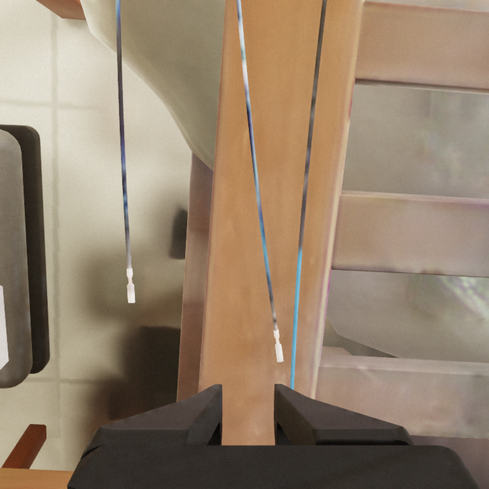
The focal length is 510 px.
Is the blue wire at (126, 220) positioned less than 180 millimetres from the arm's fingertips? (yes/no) Yes
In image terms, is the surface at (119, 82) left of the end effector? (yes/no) Yes
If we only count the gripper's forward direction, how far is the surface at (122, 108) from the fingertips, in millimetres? 35 millimetres in the pointing direction.
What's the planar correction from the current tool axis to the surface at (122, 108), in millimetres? You'd move 46 millimetres left and 98 millimetres up.
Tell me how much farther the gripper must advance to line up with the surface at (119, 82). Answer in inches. Still 1.4 inches.
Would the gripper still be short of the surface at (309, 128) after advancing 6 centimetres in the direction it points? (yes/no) No
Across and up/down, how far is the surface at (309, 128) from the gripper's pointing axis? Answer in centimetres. It's 2.3 centimetres right and 9.1 centimetres up in the gripper's frame.
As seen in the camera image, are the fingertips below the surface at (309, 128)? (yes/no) Yes.
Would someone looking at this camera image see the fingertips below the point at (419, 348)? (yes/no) Yes.
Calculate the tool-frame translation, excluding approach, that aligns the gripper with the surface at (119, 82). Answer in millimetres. The in-plane displacement from the gripper axis to the surface at (119, 82) amounts to 46 millimetres left and 107 millimetres up.
